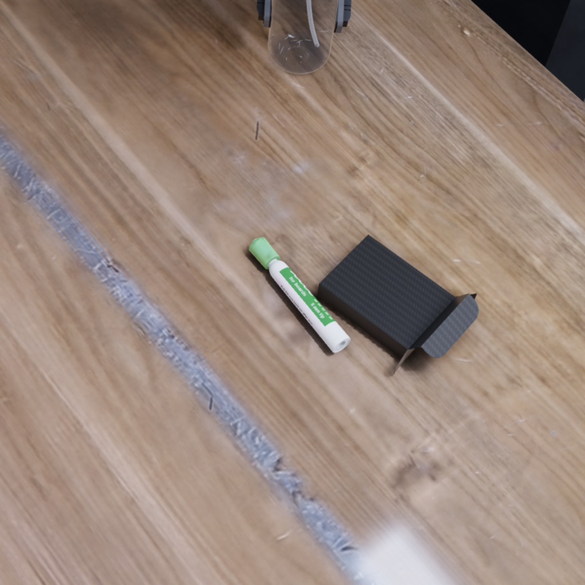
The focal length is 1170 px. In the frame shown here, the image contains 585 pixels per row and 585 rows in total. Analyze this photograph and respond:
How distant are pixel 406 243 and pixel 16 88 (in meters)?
0.387

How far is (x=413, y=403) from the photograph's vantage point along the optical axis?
3.089 ft

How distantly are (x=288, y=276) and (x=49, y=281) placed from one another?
0.199m

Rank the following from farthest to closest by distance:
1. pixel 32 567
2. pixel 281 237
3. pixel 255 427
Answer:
pixel 281 237 → pixel 255 427 → pixel 32 567

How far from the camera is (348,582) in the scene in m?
0.860

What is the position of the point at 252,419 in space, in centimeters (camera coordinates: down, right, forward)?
(10.0, -3.2, 92.3)

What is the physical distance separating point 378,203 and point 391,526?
0.985ft

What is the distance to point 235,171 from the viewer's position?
104.8 cm

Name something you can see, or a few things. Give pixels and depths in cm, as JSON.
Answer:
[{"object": "black rectangular container", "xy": [408, 300], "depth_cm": 96.9}]

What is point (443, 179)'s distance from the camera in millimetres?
1062

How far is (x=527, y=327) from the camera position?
987 mm

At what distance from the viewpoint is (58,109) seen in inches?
42.10

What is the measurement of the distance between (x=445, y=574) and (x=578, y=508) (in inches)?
4.76

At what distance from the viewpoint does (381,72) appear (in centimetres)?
112.3

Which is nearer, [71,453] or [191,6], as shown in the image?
[71,453]

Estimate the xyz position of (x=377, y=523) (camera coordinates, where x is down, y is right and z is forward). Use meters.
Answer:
(0.175, 0.064, 0.886)

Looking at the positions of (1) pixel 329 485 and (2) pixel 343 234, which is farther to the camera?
(2) pixel 343 234

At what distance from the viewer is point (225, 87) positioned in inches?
43.24
